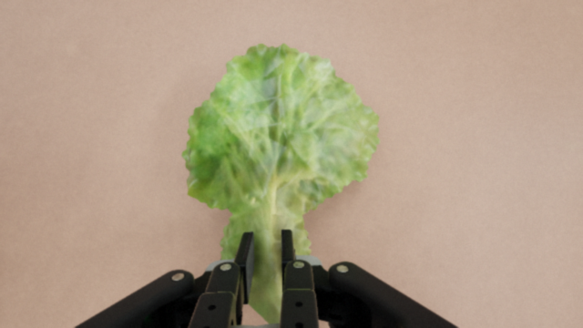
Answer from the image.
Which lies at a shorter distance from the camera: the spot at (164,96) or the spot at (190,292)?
Comparing the spot at (164,96) with the spot at (190,292), the nearer to the camera is the spot at (190,292).
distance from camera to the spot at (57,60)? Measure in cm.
The camera depth at the spot at (57,60) is 23.4 cm.
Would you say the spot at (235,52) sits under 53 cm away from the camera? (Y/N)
Y
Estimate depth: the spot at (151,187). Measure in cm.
The estimated depth of the spot at (151,187) from the camera is 22.6 cm.
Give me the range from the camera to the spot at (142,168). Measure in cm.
From the viewpoint of this photo, the spot at (142,168) is 22.7 cm away.
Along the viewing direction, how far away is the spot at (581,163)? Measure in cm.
Along the camera's viewing axis, the spot at (581,163) is 23.7 cm out.
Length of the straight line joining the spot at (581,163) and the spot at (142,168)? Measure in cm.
The 3D distance between the spot at (581,163) and the spot at (142,168) comes to 38.3 cm.
